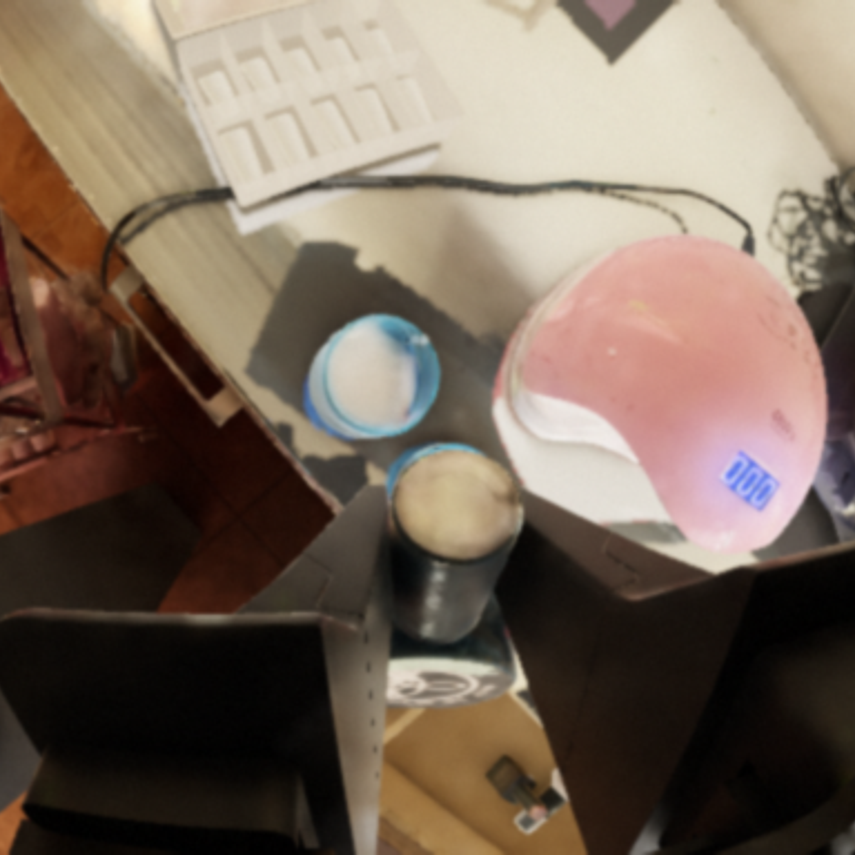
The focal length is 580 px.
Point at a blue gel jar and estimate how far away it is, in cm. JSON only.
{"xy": [390, 386], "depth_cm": 26.1}
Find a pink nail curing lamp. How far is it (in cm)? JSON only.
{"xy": [724, 395], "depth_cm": 24.5}
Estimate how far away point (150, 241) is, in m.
0.284
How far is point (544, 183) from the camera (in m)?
0.333
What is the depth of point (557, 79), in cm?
34.8
